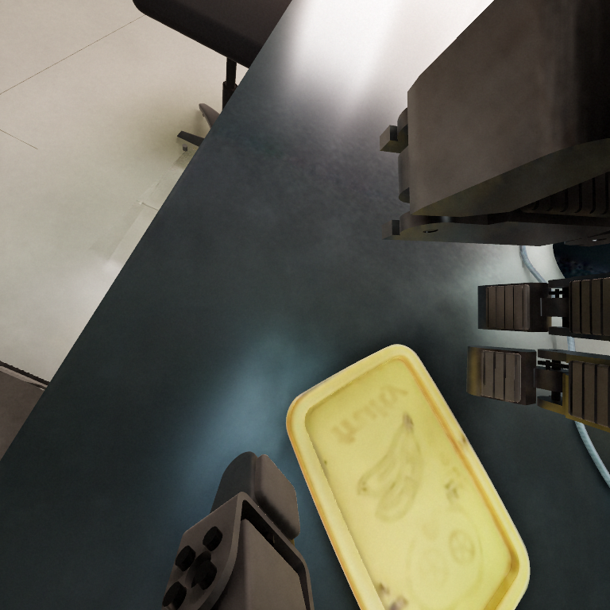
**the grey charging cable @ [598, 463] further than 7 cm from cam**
Yes

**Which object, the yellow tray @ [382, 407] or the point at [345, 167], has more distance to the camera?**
point at [345, 167]

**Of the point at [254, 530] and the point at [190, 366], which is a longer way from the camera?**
point at [190, 366]

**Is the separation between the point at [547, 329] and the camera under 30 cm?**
Yes

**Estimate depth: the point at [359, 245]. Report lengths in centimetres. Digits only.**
17.1

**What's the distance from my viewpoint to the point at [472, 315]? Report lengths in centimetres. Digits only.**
17.6

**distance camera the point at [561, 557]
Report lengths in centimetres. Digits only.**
13.4

